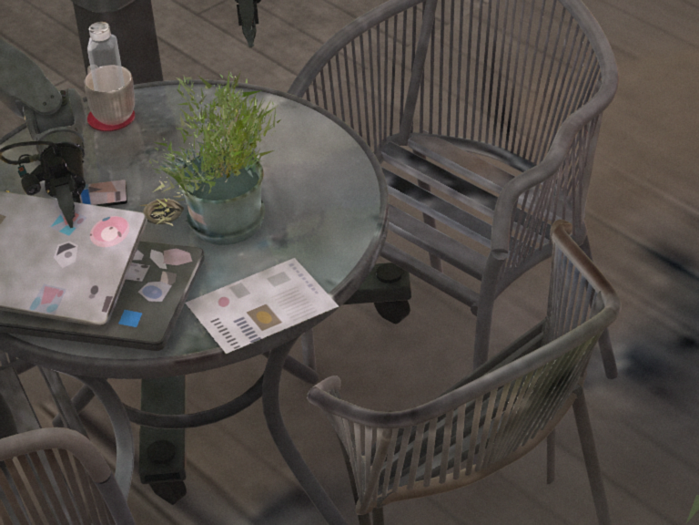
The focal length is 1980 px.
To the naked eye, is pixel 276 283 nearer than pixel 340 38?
Yes

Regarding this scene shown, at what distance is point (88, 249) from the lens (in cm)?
324.2

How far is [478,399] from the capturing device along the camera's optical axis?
3006 mm

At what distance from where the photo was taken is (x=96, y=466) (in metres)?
3.105

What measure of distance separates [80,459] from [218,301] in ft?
1.170

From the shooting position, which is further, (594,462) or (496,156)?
(496,156)

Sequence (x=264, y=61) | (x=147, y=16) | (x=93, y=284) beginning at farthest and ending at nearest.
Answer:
1. (x=264, y=61)
2. (x=147, y=16)
3. (x=93, y=284)

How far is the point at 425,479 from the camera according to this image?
127.96 inches

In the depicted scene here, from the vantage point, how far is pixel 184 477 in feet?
12.546

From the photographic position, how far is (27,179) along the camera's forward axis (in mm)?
3336

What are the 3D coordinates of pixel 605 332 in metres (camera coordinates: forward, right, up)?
(3.983, 0.515, -0.140)

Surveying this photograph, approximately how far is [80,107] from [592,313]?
94.1 centimetres

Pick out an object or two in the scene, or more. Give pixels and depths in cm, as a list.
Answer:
- potted plant (222, 189): 334.9 cm
- white printed paper (251, 316): 321.4 cm
- chair (420, 195): 389.5 cm
- clear bottle (103, 78): 358.5 cm

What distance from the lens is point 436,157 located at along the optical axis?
3998 millimetres

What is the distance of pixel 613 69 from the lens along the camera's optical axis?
144.76 inches

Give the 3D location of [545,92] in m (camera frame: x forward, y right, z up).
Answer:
(3.865, 0.383, 0.331)

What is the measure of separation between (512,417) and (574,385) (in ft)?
0.817

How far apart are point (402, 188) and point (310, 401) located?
92.2 centimetres
